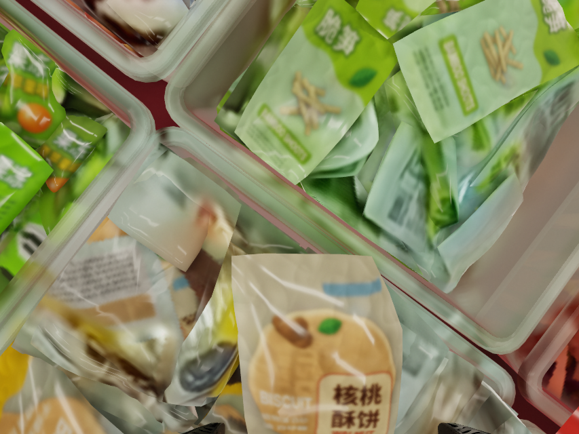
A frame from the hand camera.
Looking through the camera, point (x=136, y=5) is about 22.6 cm away.
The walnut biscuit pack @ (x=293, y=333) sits 19.5 cm from the camera.
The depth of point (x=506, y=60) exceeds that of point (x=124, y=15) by 4.6 cm.
